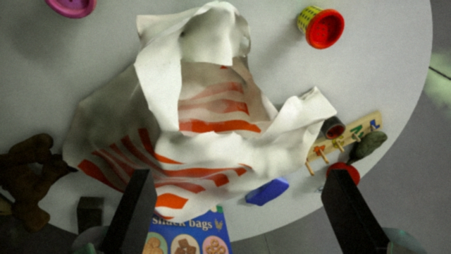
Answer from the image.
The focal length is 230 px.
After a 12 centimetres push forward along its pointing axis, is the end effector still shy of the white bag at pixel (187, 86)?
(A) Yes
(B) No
(A)
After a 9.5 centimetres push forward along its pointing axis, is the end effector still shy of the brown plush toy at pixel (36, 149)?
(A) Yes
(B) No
(A)
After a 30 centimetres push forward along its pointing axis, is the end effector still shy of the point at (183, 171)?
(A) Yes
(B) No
(B)
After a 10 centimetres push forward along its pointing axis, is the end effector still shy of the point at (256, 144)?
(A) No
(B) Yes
(B)
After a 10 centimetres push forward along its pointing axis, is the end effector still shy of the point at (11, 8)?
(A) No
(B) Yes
(B)
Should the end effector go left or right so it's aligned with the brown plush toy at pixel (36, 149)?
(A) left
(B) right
(A)
